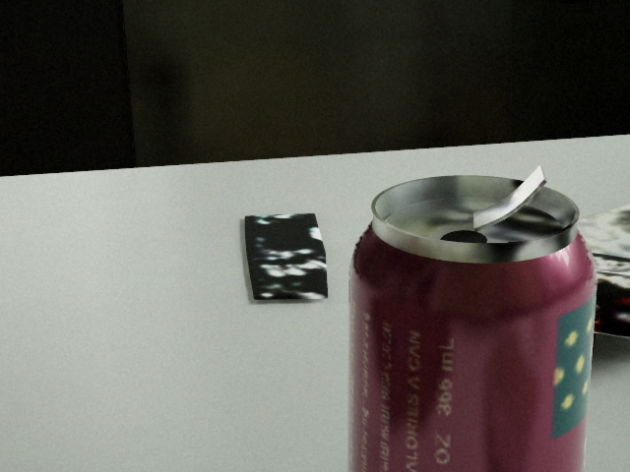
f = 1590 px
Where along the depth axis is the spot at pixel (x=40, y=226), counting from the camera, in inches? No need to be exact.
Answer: 31
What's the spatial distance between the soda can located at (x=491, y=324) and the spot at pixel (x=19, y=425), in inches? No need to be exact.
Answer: 10
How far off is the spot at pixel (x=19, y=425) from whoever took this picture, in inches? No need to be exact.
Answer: 23
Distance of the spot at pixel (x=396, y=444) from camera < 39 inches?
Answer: yes
